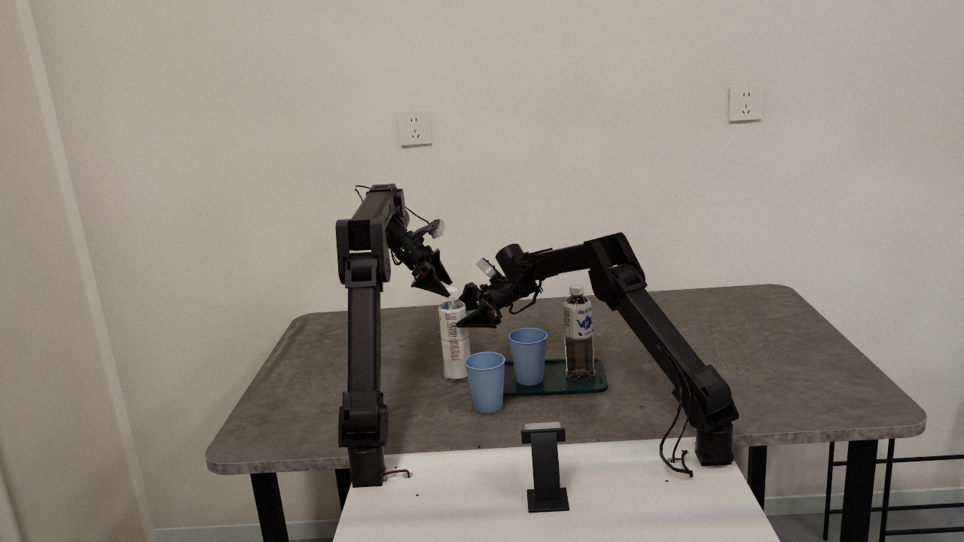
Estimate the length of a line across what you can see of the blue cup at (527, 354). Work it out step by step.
Physical size ≈ 12.7 cm
Edges: (527, 327), (527, 386)
Apparent size = 386 − 327 = 59 px
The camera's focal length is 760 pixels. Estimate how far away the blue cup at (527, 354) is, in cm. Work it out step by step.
Distance from the camera = focal length × physical size / apparent size = 760 × 12.7 / 59 = 163.6 cm
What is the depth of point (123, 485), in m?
2.234
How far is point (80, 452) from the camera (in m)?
2.029
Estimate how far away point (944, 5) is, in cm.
189.4
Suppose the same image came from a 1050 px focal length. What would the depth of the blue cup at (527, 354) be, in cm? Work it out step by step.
Distance from the camera = focal length × physical size / apparent size = 1050 × 12.7 / 59 = 226.0 cm
